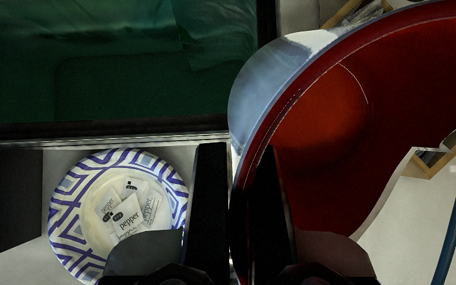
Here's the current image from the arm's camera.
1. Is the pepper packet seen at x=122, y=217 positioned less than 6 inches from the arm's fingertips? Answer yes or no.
no
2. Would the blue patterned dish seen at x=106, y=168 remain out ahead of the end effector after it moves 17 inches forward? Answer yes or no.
no
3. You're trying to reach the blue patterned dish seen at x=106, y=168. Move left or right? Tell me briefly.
Pretty sure it's left.
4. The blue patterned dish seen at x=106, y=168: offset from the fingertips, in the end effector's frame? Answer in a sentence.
Move the gripper 5.3 inches to the left, 6.7 inches down and 10.3 inches forward.
